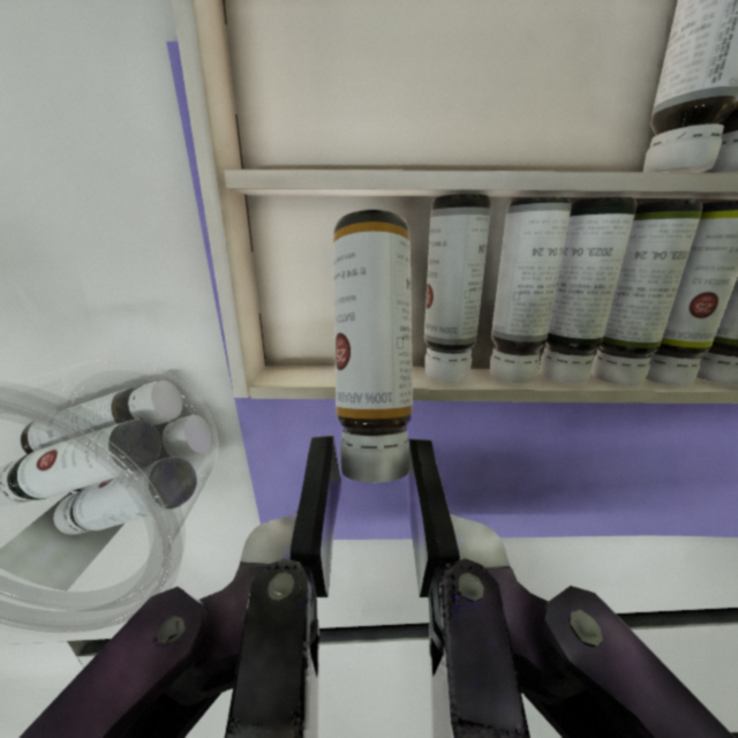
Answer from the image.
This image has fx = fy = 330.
Let me know the depth of the white bottle at (369, 368). Give it in mm.
92 mm

For the log: distance between point (348, 162) and the white bottle at (369, 368)? Give it in mm.
104 mm

Point (611, 84) is how far from the camera? Give it in mm.
133 mm

Let me know the depth of point (177, 83). Give it in mm.
134 mm

Range to point (58, 197)? Give it in mm.
151 mm

